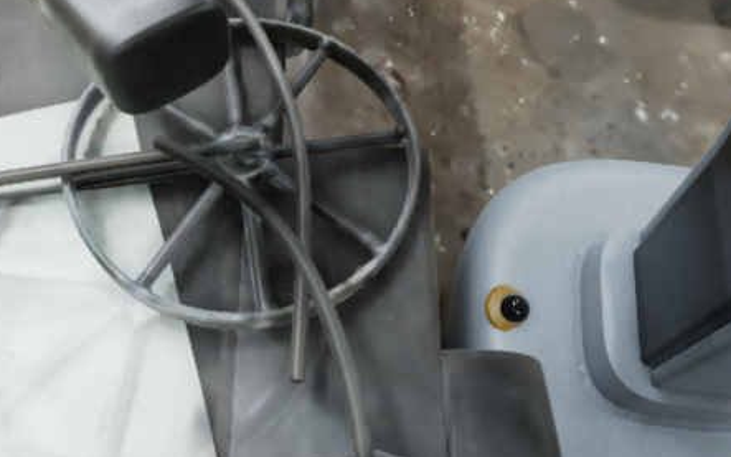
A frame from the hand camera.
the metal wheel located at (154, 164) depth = 29 cm
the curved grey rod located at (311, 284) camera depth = 24 cm
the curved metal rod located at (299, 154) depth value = 30 cm
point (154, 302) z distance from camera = 27 cm
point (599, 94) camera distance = 145 cm
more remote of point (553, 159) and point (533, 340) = point (553, 159)
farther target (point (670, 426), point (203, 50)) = point (670, 426)
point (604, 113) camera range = 144 cm
